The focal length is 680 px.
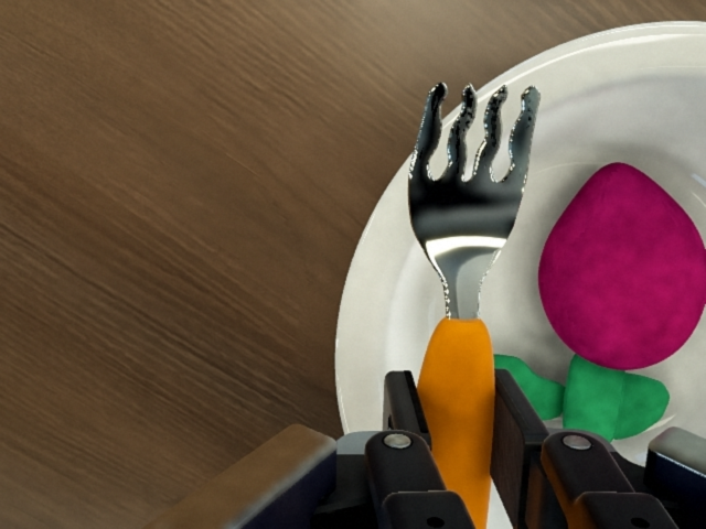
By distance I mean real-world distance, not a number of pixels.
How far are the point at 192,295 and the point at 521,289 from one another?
13.4cm

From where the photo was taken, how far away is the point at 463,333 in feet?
0.49

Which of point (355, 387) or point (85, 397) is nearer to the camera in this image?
point (355, 387)

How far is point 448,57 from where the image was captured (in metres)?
0.26

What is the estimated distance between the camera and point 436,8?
0.850 feet

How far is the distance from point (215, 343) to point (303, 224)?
0.06 metres

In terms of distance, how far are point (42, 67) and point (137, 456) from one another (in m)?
0.16

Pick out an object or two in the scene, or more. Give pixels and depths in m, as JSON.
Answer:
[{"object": "orange-handled fork", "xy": [478, 215], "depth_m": 0.153}, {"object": "plush beet", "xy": [630, 247], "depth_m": 0.237}]

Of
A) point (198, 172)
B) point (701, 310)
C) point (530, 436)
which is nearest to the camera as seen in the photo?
point (530, 436)

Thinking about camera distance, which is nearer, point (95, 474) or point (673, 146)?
point (673, 146)

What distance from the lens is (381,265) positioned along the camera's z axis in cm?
20.7

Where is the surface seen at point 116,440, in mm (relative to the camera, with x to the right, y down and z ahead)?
(-100, 74, 286)

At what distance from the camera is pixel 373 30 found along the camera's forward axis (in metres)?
0.26

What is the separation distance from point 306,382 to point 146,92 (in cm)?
13.3

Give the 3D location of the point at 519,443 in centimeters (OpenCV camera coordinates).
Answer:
(3.3, 3.6, 13.6)

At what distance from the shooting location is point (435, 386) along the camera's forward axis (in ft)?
0.50

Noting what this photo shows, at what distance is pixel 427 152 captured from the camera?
145 mm

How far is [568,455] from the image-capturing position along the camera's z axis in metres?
0.12
